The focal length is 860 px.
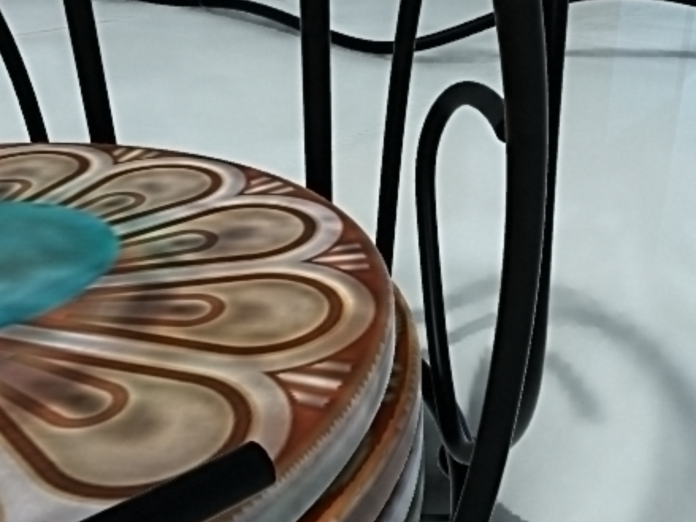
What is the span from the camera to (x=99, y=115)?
0.13 metres

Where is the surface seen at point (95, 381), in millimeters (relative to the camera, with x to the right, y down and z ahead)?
(-20, 10, 72)

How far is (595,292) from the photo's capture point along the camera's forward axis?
0.15 m

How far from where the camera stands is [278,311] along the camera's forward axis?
0.08 meters

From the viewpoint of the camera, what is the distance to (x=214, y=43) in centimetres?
34.7

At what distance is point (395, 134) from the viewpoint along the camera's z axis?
0.374 feet

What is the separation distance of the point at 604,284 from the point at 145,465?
0.11 meters

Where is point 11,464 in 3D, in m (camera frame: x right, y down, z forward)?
(-0.024, 0.015, 0.062)

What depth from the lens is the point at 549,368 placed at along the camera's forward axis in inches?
5.06

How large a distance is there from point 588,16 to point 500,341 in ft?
1.18

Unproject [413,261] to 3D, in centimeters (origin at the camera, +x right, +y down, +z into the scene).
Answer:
(1.3, 0.0, 16.5)

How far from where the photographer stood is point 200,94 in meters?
0.28

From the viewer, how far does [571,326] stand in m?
0.14

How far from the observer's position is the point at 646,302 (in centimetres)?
14.6
